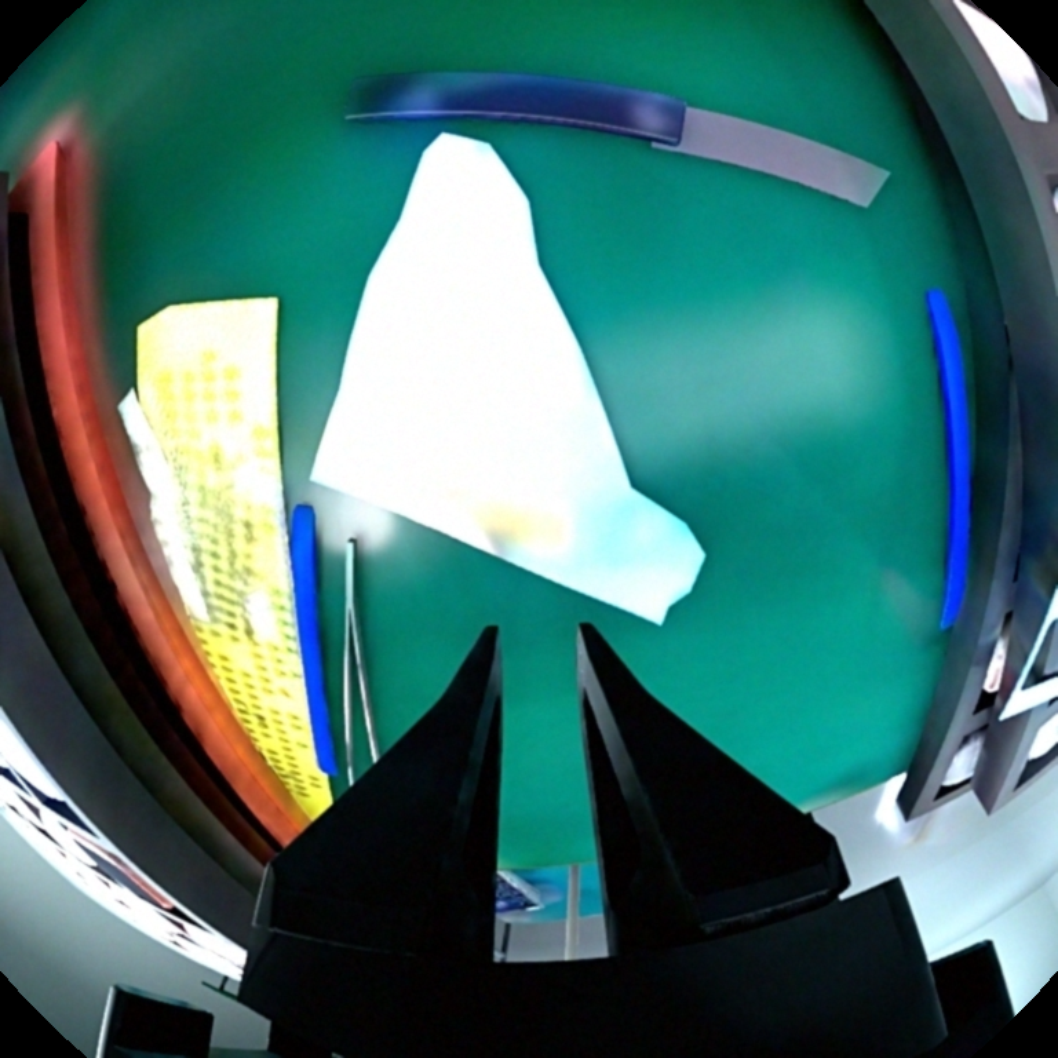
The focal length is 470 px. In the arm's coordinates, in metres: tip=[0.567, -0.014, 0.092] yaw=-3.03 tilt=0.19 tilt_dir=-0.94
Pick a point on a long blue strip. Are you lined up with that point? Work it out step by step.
Long blue strip: pixel (959, 458)
Where the gripper would land: (545, 574)
Error right in the picture ≈ 0.138 m
Error up in the picture ≈ 0.043 m
Picture right, in the arm's axes = (cos(yaw), sin(yaw)) = (cos(-3.03), sin(-3.03)) = (-0.994, -0.111)
Picture up, in the arm's axes = (-sin(yaw), cos(yaw)) = (0.111, -0.994)
Move = error right · picture right + error up · picture up = 0.138 · (-0.994, -0.111) + 0.043 · (0.111, -0.994) = (-0.132, -0.058) m
Target = tip + move = (0.567, -0.014) + (-0.132, -0.058) = (0.435, -0.072) m
Length of the move = √((-0.132)² + (-0.058)²) = 0.144 m
Lined up (within 0.02 m)? 0.144 ≥ 0.02, so no
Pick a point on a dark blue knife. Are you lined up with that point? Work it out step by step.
Dark blue knife: pixel (683, 132)
Where the gripper would land: (545, 574)
Error right in the picture ≈ 0.038 m
Error up in the picture ≈ 0.127 m
Picture right, in the arm's axes = (cos(yaw), sin(yaw)) = (cos(-3.03), sin(-3.03)) = (-0.994, -0.111)
Picture up, in the arm's axes = (-sin(yaw), cos(yaw)) = (0.111, -0.994)
Move = error right · picture right + error up · picture up = 0.038 · (-0.994, -0.111) + 0.127 · (0.111, -0.994) = (-0.024, -0.130) m
Target = tip + move = (0.567, -0.014) + (-0.024, -0.130) = (0.543, -0.144) m
Length of the move = √((-0.024)² + (-0.130)²) = 0.132 m
Lined up (within 0.02 m)? 0.132 ≥ 0.02, so no
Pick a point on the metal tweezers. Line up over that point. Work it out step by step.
Metal tweezers: pixel (351, 561)
Where the gripper would land: (545, 574)
Error right in the picture ≈ -0.060 m
Error up in the picture ≈ 0.006 m
Picture right, in the arm's axes = (cos(yaw), sin(yaw)) = (cos(-3.03), sin(-3.03)) = (-0.994, -0.111)
Picture up, in the arm's axes = (-sin(yaw), cos(yaw)) = (0.111, -0.994)
Move = error right · picture right + error up · picture up = -0.060 · (-0.994, -0.111) + 0.006 · (0.111, -0.994) = (0.060, 0.001) m
Target = tip + move = (0.567, -0.014) + (0.060, 0.001) = (0.627, -0.013) m
Length of the move = √(0.060² + 0.001²) = 0.060 m
Lined up to begin with (within 0.02 m)? 0.060 ≥ 0.02, so no
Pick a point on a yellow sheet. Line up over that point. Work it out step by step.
Yellow sheet: pixel (219, 424)
Where the gripper would land: (545, 574)
Error right in the picture ≈ -0.105 m
Error up in the picture ≈ 0.051 m
Picture right, in the arm's axes = (cos(yaw), sin(yaw)) = (cos(-3.03), sin(-3.03)) = (-0.994, -0.111)
Picture up, in the arm's axes = (-sin(yaw), cos(yaw)) = (0.111, -0.994)
Move = error right · picture right + error up · picture up = -0.105 · (-0.994, -0.111) + 0.051 · (0.111, -0.994) = (0.110, -0.039) m
Target = tip + move = (0.567, -0.014) + (0.110, -0.039) = (0.677, -0.053) m
Length of the move = √(0.110² + (-0.039)²) = 0.117 m
Lined up to begin with (within 0.02 m)? 0.117 ≥ 0.02, so no
